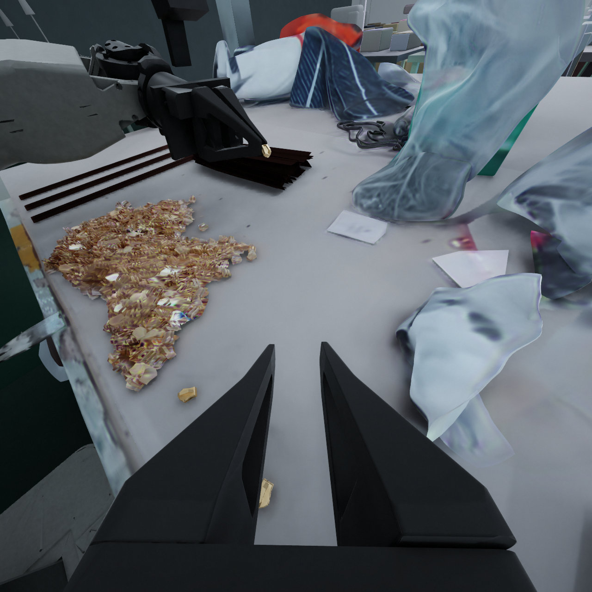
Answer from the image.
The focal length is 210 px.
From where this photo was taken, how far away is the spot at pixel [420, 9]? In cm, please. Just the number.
24.7
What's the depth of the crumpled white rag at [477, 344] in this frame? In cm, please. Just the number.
13.2
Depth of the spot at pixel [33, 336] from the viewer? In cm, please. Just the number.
21.1
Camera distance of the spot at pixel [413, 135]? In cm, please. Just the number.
25.8
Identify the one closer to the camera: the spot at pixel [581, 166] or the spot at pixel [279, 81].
spot at pixel [581, 166]
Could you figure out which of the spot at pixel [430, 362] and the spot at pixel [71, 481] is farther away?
spot at pixel [71, 481]
